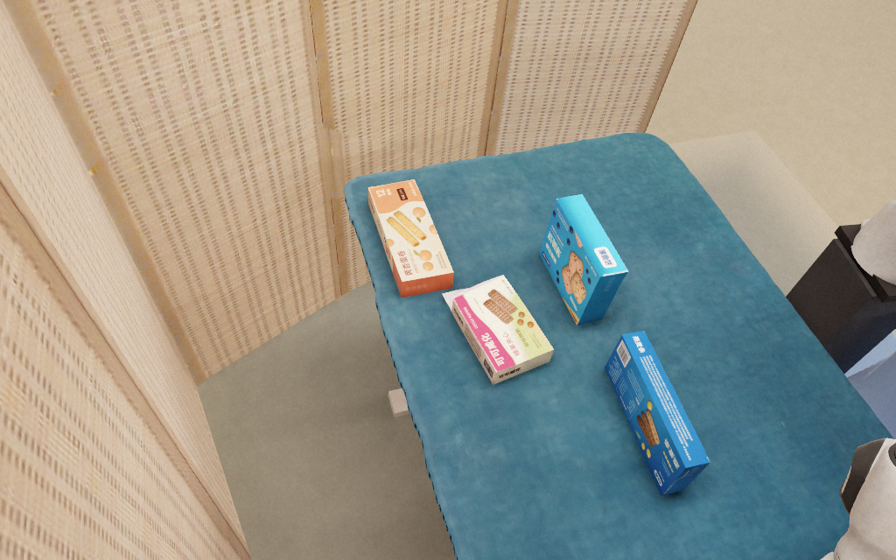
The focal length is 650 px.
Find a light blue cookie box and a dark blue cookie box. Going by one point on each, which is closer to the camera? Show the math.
Light blue cookie box: at (575, 262), depth ≈ 105.6 cm
Dark blue cookie box: at (649, 382), depth ≈ 92.7 cm
Depths: 92.7 < 105.6
Closer: dark blue cookie box
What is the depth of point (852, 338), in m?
1.321
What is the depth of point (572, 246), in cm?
105.3
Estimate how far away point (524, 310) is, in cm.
106.1
